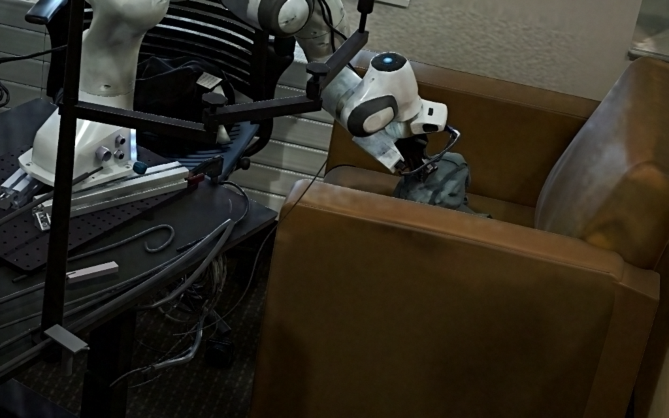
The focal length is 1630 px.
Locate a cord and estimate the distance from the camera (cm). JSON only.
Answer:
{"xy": [132, 284], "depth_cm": 269.8}

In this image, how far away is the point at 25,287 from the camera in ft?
8.717

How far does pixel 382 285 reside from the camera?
125.67 inches

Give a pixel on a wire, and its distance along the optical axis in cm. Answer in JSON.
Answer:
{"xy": [171, 362], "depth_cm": 270.7}

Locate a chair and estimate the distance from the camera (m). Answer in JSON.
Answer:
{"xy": [274, 62], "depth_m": 3.746}

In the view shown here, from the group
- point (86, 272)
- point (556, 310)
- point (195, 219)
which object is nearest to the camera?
point (86, 272)

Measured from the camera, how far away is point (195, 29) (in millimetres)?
3814

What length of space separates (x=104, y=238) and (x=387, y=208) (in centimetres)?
61.6

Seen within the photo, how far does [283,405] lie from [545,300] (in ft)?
2.001

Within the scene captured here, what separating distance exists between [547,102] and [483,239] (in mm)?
692

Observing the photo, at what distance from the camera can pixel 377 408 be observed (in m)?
3.333

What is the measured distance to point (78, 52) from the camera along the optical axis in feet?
7.474

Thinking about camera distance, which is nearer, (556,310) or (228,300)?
(556,310)

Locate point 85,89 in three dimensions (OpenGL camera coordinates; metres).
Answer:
(-0.430, 0.206, -2.826)

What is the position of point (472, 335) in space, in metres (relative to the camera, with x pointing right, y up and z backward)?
(0.271, -0.248, -3.205)

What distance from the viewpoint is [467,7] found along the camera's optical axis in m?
3.898

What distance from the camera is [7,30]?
13.117 feet

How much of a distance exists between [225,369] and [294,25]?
1133 millimetres

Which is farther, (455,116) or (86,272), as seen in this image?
(455,116)

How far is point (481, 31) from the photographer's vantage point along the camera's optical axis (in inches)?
154.30
